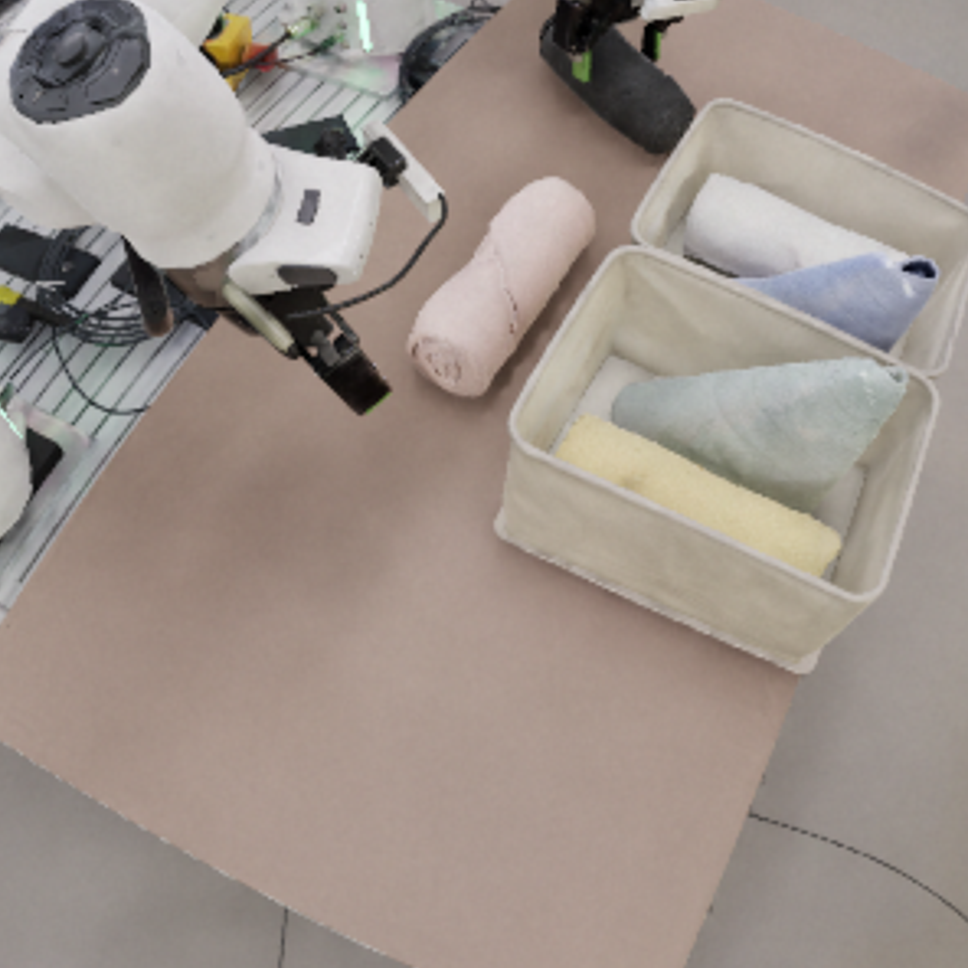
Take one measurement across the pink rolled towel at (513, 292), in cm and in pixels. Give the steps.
True size ≈ 7.3 cm
Edge pixels: (471, 261), (539, 311)
Size in pixels = √((539 - 471)² + (311 - 261)²) = 84 px
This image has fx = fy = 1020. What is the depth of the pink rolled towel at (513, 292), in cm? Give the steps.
Depth = focal length × true size / size in pixels = 1020 × 7.3 / 84 = 88.6 cm
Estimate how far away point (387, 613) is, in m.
0.778
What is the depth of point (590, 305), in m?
0.784
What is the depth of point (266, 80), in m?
1.192
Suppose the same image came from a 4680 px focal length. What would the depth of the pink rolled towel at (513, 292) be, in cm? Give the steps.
Depth = focal length × true size / size in pixels = 4680 × 7.3 / 84 = 406.7 cm
